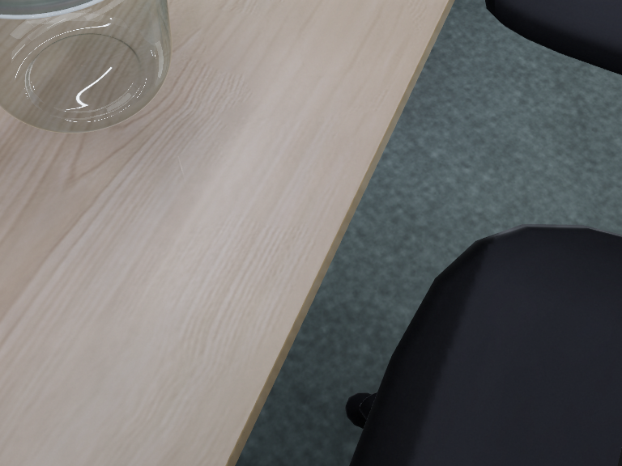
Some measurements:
### What's the distance between pixel x=68, y=217 and pixel x=3, y=217? Answer in inches. Reply in plain English.
The distance is about 0.9 in.

### Which one is more distant from the lens: pixel x=547, y=237 or pixel x=68, y=217? Reply in plain English.
That would be pixel x=547, y=237.

### What's the z-distance of pixel x=254, y=416 from the camera? Answer in inches. Reply in plain English.
About 8.9 in.

### Compute the depth of pixel x=138, y=261 in camera coordinates. Answer in inches. Reply in plain English.
Maybe 9.7 in.

### Please report the distance between the lens and pixel x=166, y=243. Answer in inches. Reply in plain English.
The depth is 9.8 in.

### Depth to pixel x=3, y=217, please. Answer in inches. Reply in plain English.
About 9.9 in.

